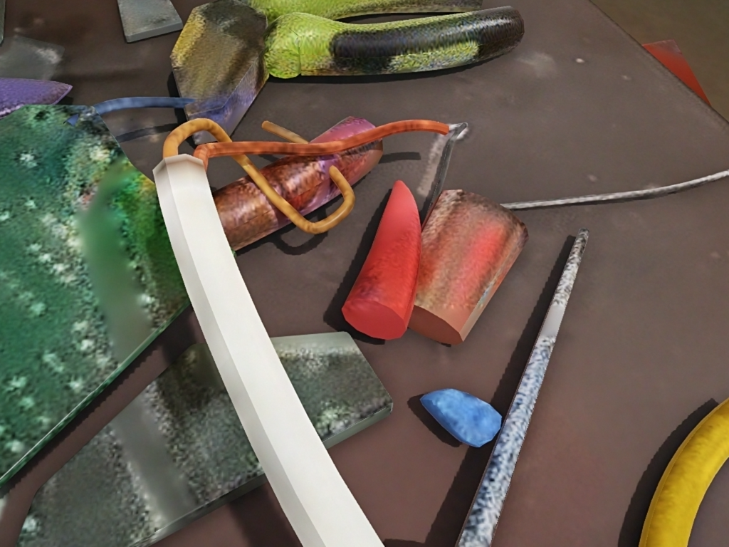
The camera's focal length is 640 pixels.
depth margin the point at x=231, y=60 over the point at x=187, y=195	100 mm
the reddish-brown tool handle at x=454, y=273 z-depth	152 mm
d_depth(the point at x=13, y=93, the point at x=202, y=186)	92 mm
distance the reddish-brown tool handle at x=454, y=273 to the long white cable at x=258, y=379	79 mm
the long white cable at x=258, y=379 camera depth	83 mm
